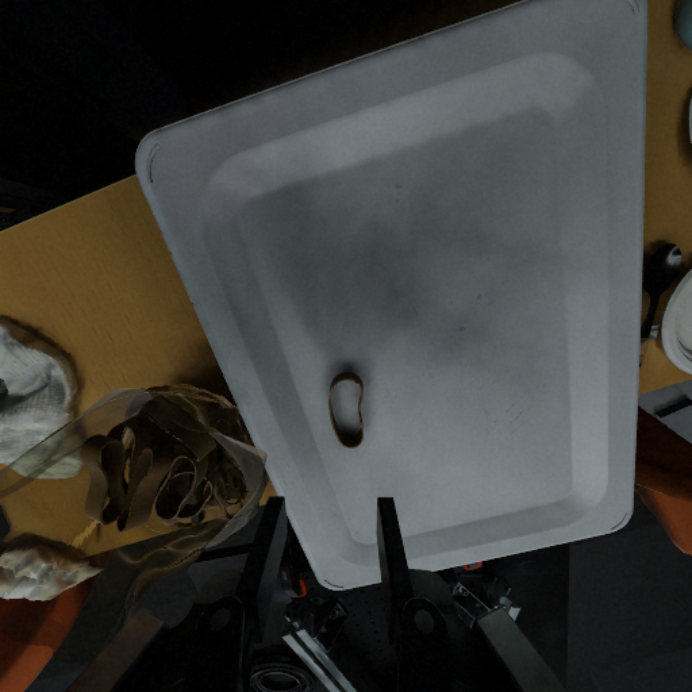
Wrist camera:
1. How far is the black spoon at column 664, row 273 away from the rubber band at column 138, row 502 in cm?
Approximately 56.0 cm
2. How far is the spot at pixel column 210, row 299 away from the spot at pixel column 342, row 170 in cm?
Approximately 10.6 cm
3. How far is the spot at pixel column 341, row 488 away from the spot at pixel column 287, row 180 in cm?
Approximately 21.6 cm
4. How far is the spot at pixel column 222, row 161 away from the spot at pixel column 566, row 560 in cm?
Approximately 66.4 cm
